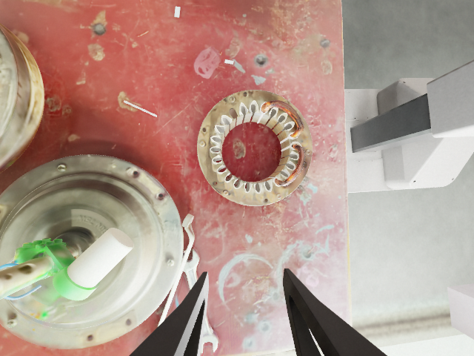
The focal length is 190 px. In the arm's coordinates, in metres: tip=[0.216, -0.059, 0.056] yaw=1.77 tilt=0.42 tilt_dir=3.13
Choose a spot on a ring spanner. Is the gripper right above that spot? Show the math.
Ring spanner: at (185, 224)
Going straight down, the gripper lands at: (231, 229)
Offset right in the picture ~ -0.061 m
Offset up in the picture ~ 0.014 m
Picture right, in the arm's axes = (cos(yaw), sin(yaw)) = (cos(1.77), sin(1.77)) = (-0.198, 0.980)
Picture up, in the arm's axes = (-sin(yaw), cos(yaw)) = (-0.980, -0.198)
Move = offset right * picture right + offset up * picture up = -0.061 * (-0.198, 0.980) + 0.014 * (-0.980, -0.198) = (-0.002, -0.063) m
Goal = tip + move = (0.216, -0.059) + (-0.002, -0.063) = (0.214, -0.122) m
Distance to move = sqrt((-0.002)**2 + (-0.063)**2) = 0.063 m
Lined up (within 0.02 m)? 0.063 >= 0.02, so no
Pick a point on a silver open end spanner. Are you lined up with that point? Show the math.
Silver open end spanner: at (190, 264)
Going straight down, the gripper lands at: (231, 229)
Offset right in the picture ~ -0.057 m
Offset up in the picture ~ -0.044 m
Picture right, in the arm's axes = (cos(yaw), sin(yaw)) = (cos(1.77), sin(1.77)) = (-0.198, 0.980)
Picture up, in the arm's axes = (-sin(yaw), cos(yaw)) = (-0.980, -0.198)
Move = offset right * picture right + offset up * picture up = -0.057 * (-0.198, 0.980) + (-0.044) * (-0.980, -0.198) = (0.054, -0.047) m
Goal = tip + move = (0.216, -0.059) + (0.054, -0.047) = (0.270, -0.106) m
Distance to move = sqrt(0.054**2 + (-0.047)**2) = 0.072 m
Lined up (within 0.02 m)? 0.072 >= 0.02, so no
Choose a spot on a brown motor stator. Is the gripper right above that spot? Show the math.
Brown motor stator: at (245, 104)
Going straight down, the gripper lands at: (231, 229)
Offset right in the picture ~ 0.013 m
Offset up in the picture ~ 0.163 m
Picture right, in the arm's axes = (cos(yaw), sin(yaw)) = (cos(1.77), sin(1.77)) = (-0.198, 0.980)
Picture up, in the arm's axes = (-sin(yaw), cos(yaw)) = (-0.980, -0.198)
Move = offset right * picture right + offset up * picture up = 0.013 * (-0.198, 0.980) + 0.163 * (-0.980, -0.198) = (-0.162, -0.020) m
Goal = tip + move = (0.216, -0.059) + (-0.162, -0.020) = (0.054, -0.079) m
Distance to move = sqrt((-0.162)**2 + (-0.020)**2) = 0.163 m
Lined up (within 0.02 m)? 0.163 >= 0.02, so no
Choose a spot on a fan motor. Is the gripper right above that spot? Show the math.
Fan motor: at (68, 268)
Going straight down, the gripper lands at: (231, 229)
Offset right in the picture ~ -0.140 m
Offset up in the picture ~ -0.004 m
Picture right, in the arm's axes = (cos(yaw), sin(yaw)) = (cos(1.77), sin(1.77)) = (-0.198, 0.980)
Picture up, in the arm's axes = (-sin(yaw), cos(yaw)) = (-0.980, -0.198)
Move = offset right * picture right + offset up * picture up = -0.140 * (-0.198, 0.980) + (-0.004) * (-0.980, -0.198) = (0.032, -0.136) m
Goal = tip + move = (0.216, -0.059) + (0.032, -0.136) = (0.248, -0.195) m
Distance to move = sqrt(0.032**2 + (-0.136)**2) = 0.140 m
Lined up (within 0.02 m)? 0.140 >= 0.02, so no
